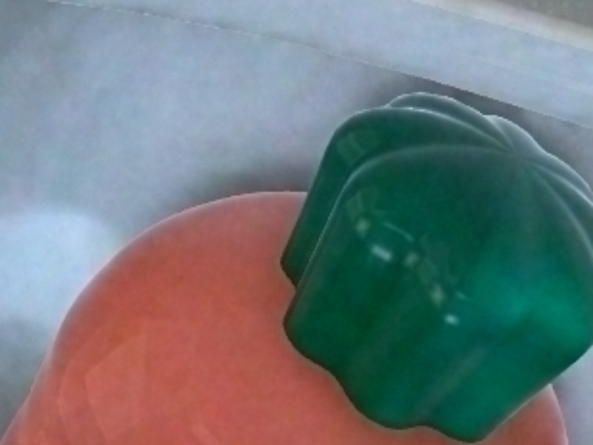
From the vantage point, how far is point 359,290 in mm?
61

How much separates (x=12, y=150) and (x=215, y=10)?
0.260ft

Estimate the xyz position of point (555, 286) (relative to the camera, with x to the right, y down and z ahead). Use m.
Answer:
(0.013, 0.003, 0.060)

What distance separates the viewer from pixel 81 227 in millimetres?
105

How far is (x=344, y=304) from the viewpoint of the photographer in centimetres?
6.2

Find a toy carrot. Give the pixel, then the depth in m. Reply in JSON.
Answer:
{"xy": [288, 365], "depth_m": 0.065}

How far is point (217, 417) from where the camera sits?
64 mm

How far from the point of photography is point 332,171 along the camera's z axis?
6.5 cm

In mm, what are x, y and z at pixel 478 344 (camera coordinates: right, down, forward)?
(9, 6, 59)

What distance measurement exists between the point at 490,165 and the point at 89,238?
51 mm

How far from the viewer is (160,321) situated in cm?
6.8

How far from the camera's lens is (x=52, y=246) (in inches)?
4.19

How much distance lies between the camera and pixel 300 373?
6.5 cm
